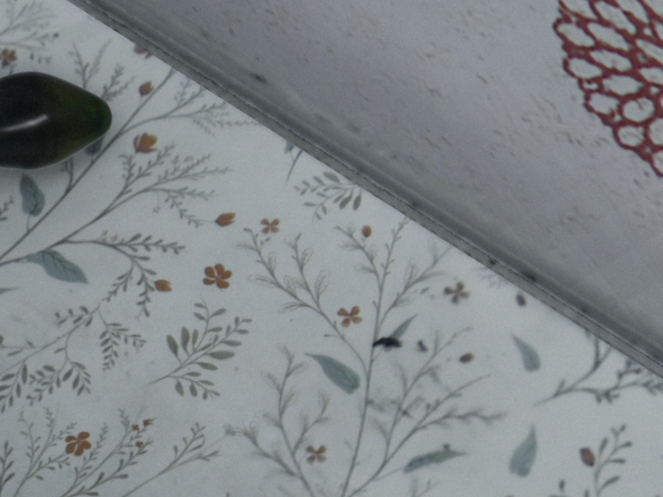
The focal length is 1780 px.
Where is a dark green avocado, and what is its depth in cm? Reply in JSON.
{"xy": [45, 128], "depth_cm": 103.3}
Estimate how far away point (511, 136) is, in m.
1.030
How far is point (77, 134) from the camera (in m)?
1.045
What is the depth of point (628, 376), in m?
0.973
